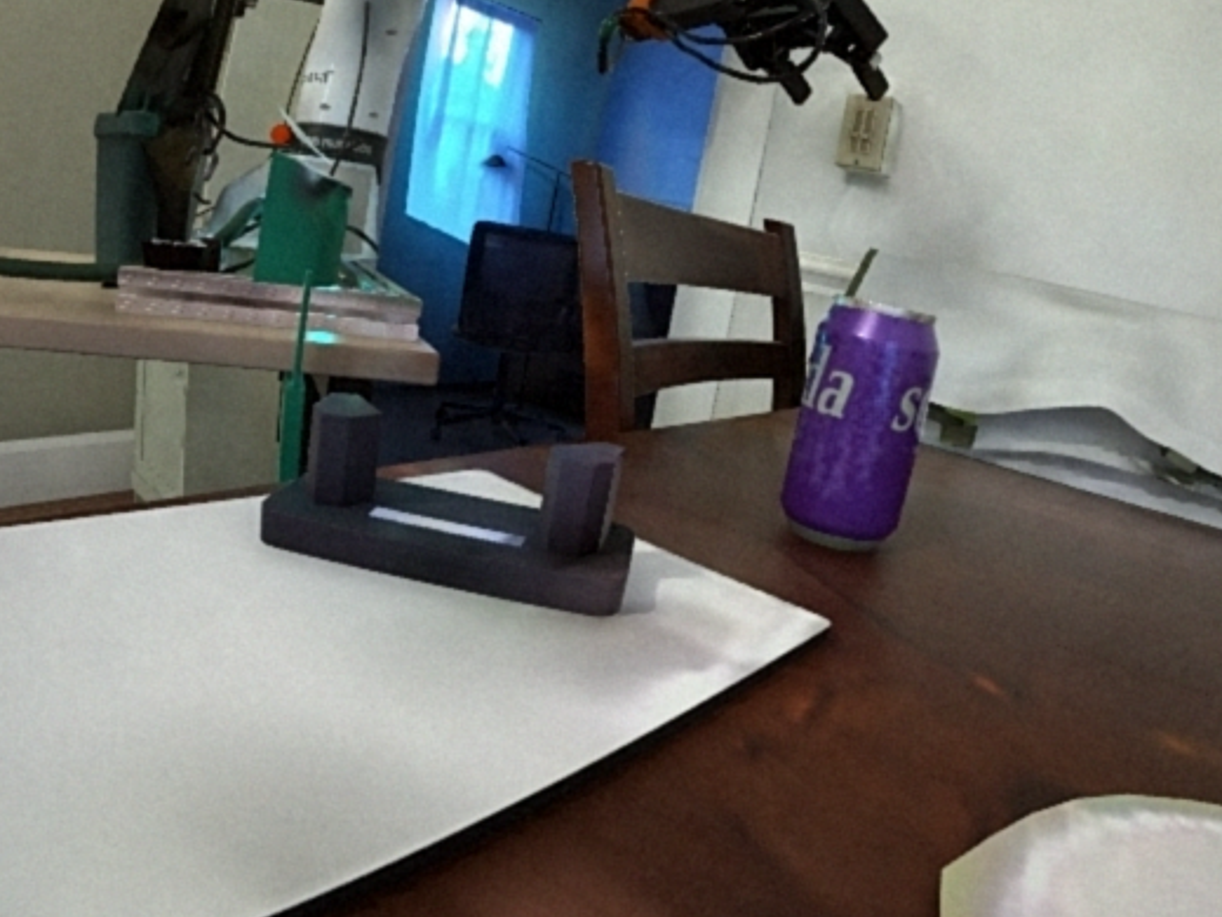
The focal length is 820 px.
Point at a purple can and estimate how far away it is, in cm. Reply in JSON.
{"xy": [830, 466], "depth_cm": 39.9}
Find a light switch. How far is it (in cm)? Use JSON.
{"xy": [875, 156], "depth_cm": 108.2}
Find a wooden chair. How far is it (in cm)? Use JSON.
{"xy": [619, 248], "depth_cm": 62.5}
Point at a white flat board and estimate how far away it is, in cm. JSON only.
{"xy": [266, 720], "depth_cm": 17.2}
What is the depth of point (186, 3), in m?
0.617
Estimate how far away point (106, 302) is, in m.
0.601
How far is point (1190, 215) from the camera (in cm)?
90.4
